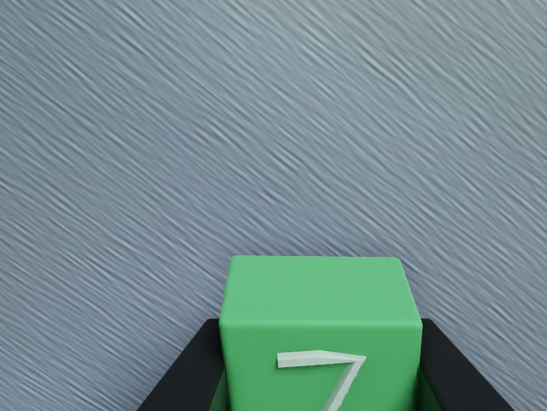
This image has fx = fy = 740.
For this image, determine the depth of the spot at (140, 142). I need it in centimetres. 15.0 centimetres.
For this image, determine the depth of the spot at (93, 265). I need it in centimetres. 16.0 centimetres.
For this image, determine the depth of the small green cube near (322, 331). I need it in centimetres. 10.7 centimetres.
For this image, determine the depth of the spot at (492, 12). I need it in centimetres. 13.9 centimetres.
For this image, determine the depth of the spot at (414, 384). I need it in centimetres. 11.0 centimetres.
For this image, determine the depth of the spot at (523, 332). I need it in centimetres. 16.3 centimetres.
